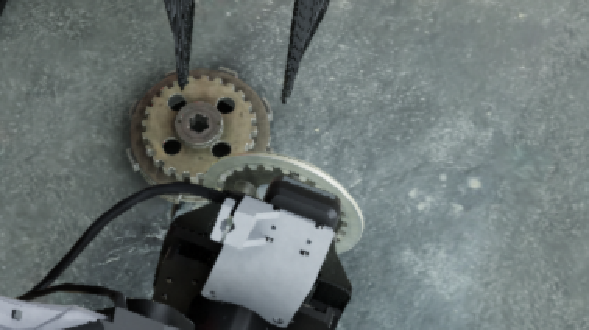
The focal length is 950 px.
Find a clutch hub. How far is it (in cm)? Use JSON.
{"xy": [184, 162], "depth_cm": 73.5}
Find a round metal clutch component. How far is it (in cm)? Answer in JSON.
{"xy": [134, 133], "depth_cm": 75.6}
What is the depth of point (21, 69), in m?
0.806
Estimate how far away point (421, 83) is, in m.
0.770
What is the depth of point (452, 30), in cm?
78.4
